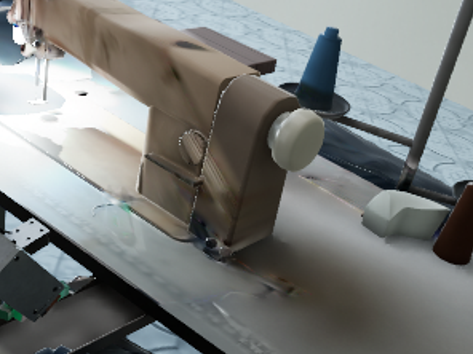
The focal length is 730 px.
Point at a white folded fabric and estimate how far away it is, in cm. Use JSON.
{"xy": [401, 220], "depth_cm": 109.6}
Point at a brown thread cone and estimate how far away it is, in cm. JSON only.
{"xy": [472, 211], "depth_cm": 103.8}
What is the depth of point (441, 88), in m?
1.080
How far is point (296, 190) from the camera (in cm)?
115.1
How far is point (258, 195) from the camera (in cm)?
93.3
